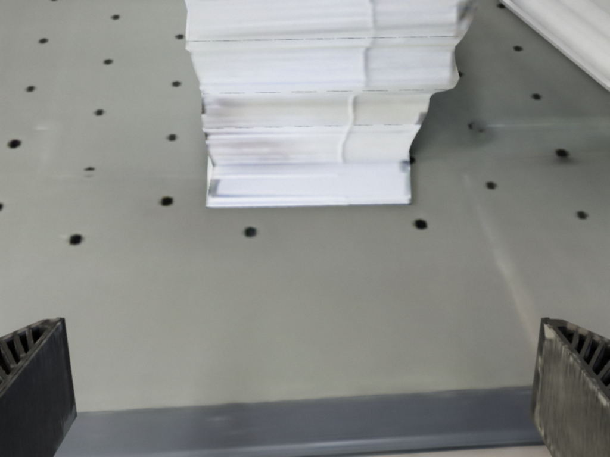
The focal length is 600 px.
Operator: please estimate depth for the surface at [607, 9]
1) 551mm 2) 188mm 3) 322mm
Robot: 3)
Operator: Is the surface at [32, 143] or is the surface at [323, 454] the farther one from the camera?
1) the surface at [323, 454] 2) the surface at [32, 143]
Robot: 2)
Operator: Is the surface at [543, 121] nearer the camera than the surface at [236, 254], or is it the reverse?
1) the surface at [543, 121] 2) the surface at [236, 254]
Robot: 2)
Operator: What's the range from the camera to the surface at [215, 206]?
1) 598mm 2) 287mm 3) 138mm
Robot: 2)
